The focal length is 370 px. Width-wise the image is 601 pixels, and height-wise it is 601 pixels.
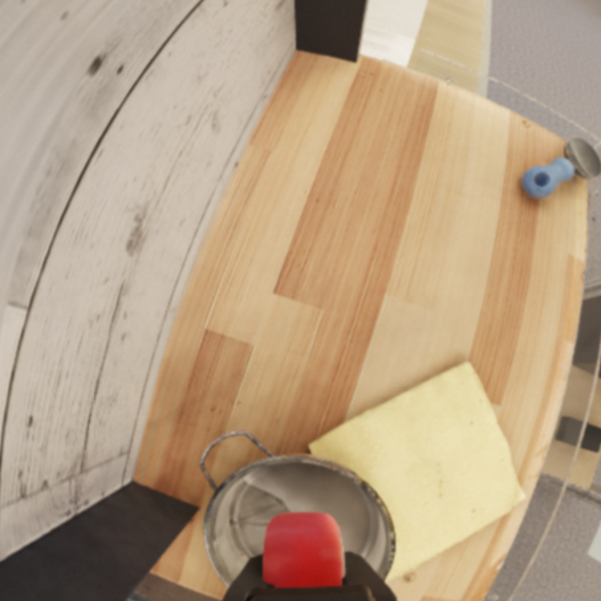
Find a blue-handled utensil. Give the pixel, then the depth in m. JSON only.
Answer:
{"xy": [576, 159], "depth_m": 0.223}

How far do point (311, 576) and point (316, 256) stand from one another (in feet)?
0.533

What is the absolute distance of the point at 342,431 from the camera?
186 mm

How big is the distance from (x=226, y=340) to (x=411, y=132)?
0.183 m

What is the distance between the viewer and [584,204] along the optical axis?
219 mm

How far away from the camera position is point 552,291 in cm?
20.6

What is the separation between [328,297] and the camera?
8.11 inches

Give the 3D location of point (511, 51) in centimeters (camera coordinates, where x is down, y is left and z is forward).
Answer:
(-94.3, -76.1, 98.3)

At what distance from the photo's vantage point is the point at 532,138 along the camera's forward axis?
22.8cm

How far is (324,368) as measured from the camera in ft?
0.653

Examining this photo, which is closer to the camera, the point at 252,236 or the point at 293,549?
the point at 293,549

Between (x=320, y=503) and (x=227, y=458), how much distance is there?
0.191ft

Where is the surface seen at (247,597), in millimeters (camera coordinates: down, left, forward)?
(60, 11, 57)

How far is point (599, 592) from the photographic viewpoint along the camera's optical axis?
2.088ft

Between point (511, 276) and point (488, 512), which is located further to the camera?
point (511, 276)

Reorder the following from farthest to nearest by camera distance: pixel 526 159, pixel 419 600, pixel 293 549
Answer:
1. pixel 526 159
2. pixel 419 600
3. pixel 293 549

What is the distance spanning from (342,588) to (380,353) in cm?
14.8

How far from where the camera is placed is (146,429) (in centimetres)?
19.3
